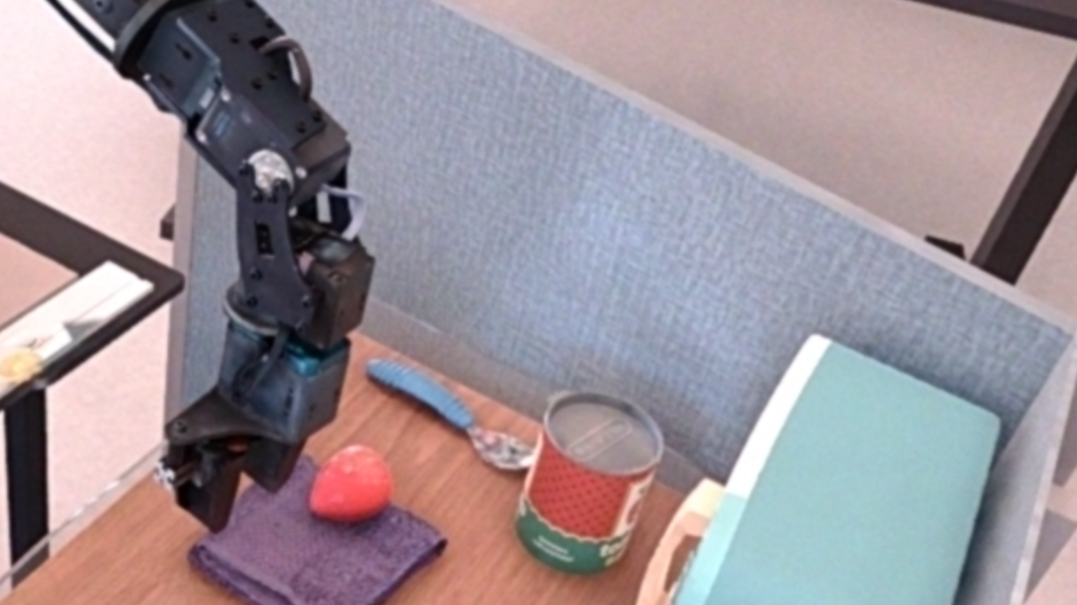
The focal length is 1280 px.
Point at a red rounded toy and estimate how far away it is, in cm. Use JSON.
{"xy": [360, 473], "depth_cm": 68.9}
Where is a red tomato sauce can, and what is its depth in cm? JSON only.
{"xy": [589, 482], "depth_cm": 67.8}
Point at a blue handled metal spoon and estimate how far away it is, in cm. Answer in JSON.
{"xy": [487, 441], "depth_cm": 79.5}
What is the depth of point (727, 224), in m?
0.745
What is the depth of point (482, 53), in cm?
82.7
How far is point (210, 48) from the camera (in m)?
0.474
